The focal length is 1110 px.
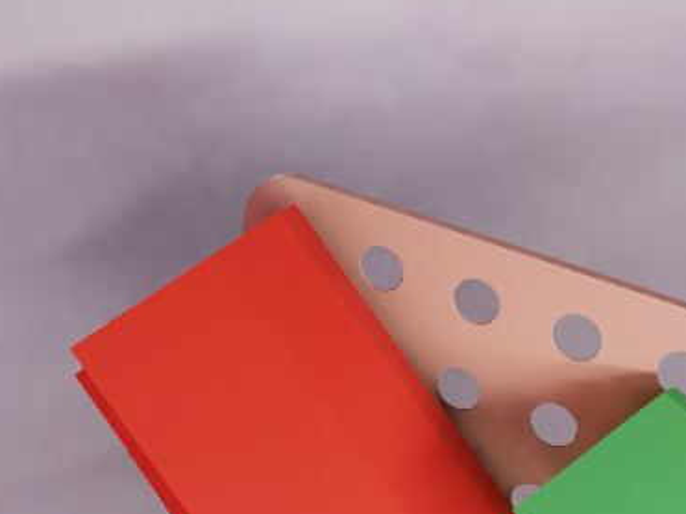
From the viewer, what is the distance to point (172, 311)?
400 millimetres

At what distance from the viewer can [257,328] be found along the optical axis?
0.412 meters

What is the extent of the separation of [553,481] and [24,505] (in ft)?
1.881

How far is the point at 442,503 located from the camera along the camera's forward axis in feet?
1.414

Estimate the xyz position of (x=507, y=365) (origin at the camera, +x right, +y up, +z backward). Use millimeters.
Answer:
(67, -44, -451)

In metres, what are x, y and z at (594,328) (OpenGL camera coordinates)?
(0.228, -0.065, -0.998)

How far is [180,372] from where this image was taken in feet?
1.298

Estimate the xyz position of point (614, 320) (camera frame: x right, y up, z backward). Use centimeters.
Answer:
(10.4, -2.4, -42.0)

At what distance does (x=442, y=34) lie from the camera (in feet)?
2.401

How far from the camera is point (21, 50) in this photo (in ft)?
2.067

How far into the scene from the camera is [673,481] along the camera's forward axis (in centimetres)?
38.9

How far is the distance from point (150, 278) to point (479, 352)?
1.191ft

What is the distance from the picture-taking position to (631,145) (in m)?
0.866

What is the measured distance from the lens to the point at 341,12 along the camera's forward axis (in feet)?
2.272
